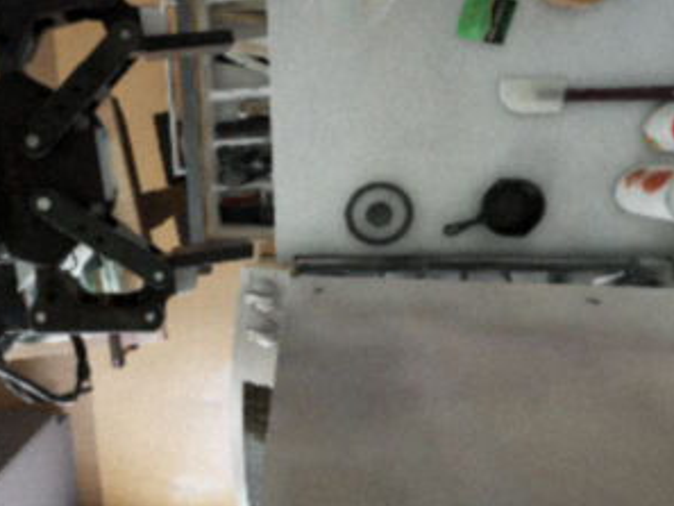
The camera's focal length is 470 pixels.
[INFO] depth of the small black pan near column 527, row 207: 87.7 cm
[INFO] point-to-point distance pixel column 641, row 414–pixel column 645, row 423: 0.6 cm
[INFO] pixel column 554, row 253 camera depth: 90.1 cm
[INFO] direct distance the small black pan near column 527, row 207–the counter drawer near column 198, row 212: 56.1 cm
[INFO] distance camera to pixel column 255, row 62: 89.6 cm
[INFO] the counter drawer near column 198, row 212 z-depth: 88.0 cm
